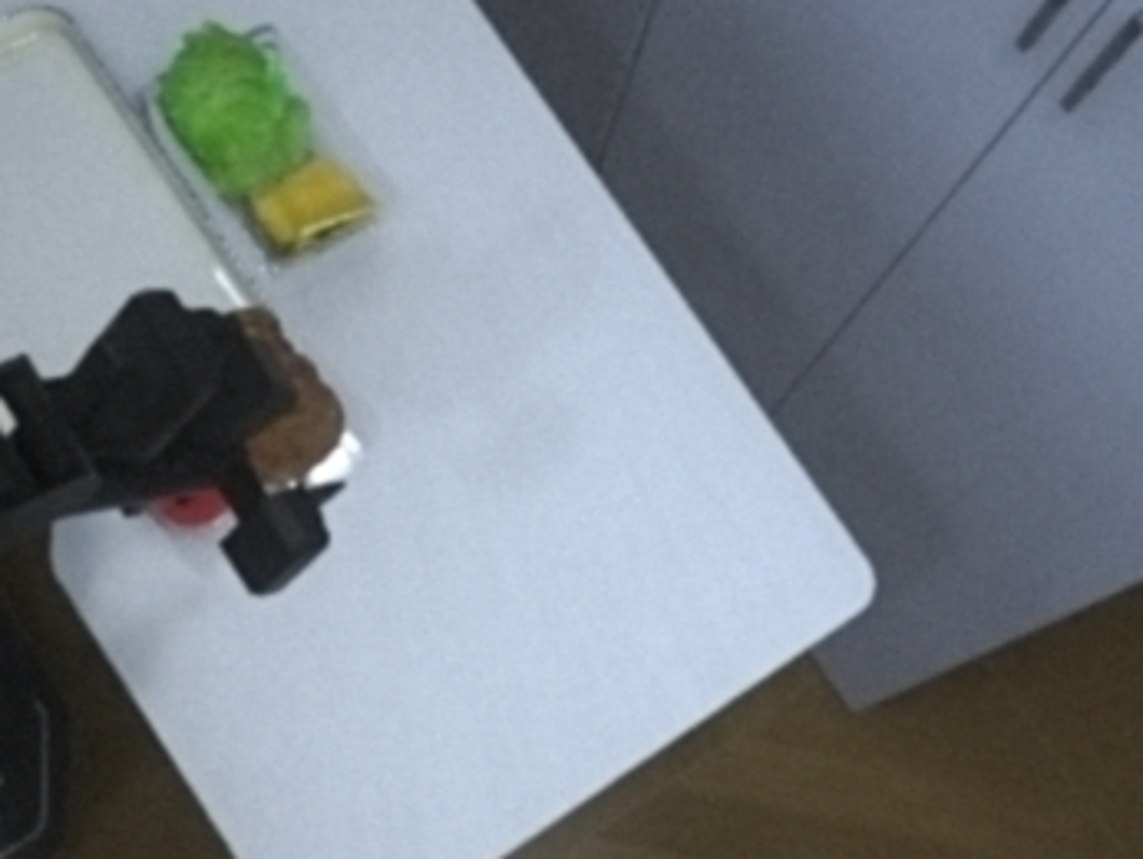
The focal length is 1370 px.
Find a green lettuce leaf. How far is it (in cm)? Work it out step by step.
Position in the image: (229, 74)
Edges: (176, 56), (273, 139)
Span in the image = √((273 − 176)² + (139 − 56)²) = 128 px
Real span ≈ 10.5 cm
Distance = focal length × real span / span in the image = 1370 × 10.5 / 128 = 112.4 cm
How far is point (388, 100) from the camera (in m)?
1.269
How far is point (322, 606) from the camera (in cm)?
114.8
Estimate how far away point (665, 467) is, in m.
1.237
